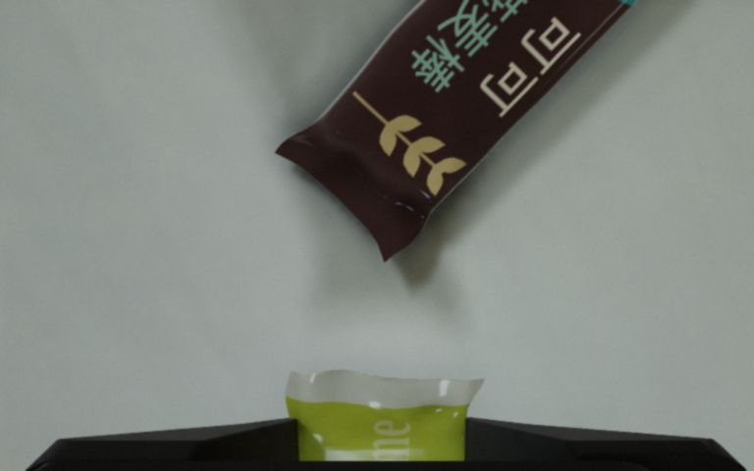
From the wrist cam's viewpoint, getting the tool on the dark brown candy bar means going up.
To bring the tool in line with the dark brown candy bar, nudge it right.
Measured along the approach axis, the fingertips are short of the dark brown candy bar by 0.3 inches.
